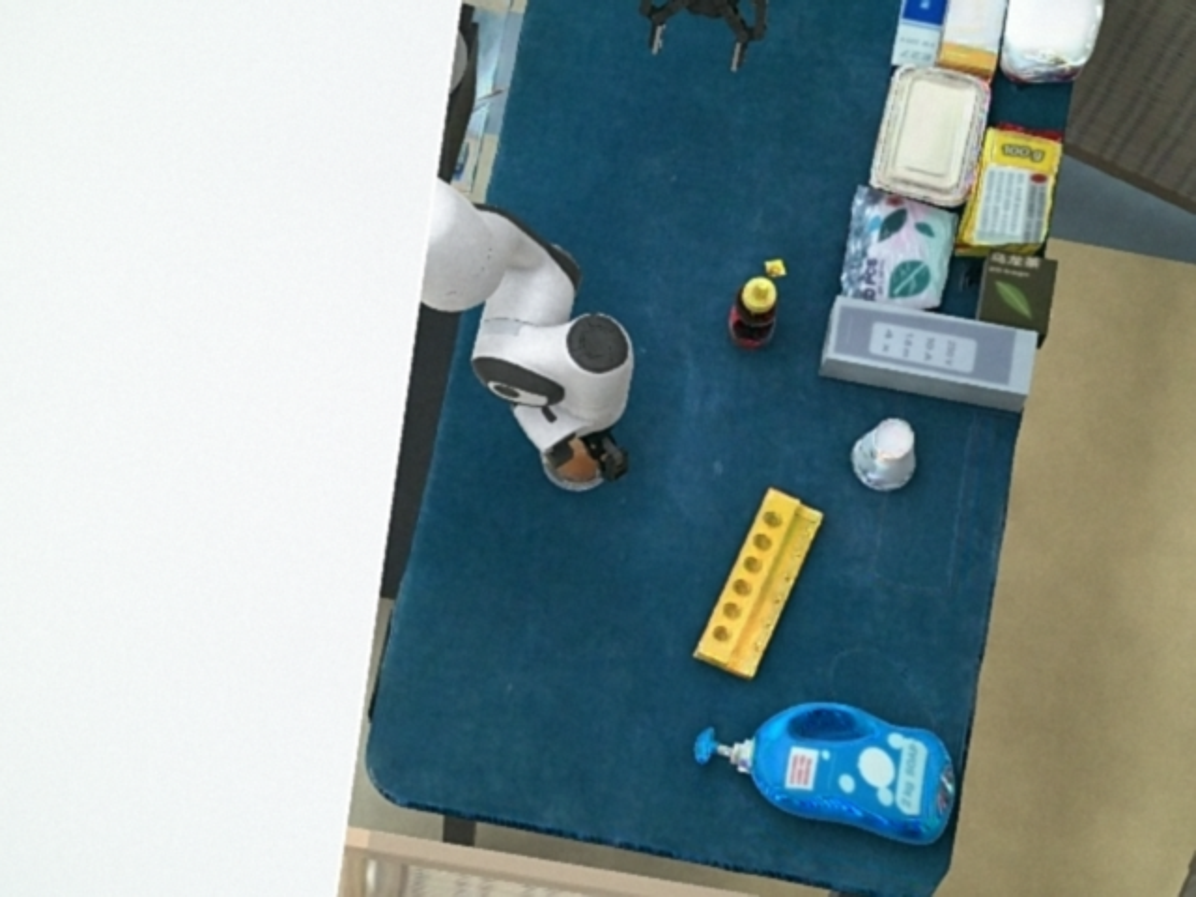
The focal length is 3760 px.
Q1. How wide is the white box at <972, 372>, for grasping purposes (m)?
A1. about 0.10 metres

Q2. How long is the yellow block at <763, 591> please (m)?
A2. about 0.23 metres

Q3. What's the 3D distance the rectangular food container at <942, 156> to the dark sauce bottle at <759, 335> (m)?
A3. about 0.33 metres

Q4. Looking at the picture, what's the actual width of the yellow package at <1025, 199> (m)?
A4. about 0.10 metres

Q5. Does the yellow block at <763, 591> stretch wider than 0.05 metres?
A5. yes

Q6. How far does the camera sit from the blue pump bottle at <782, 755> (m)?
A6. about 4.39 metres

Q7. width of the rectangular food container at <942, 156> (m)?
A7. about 0.13 metres

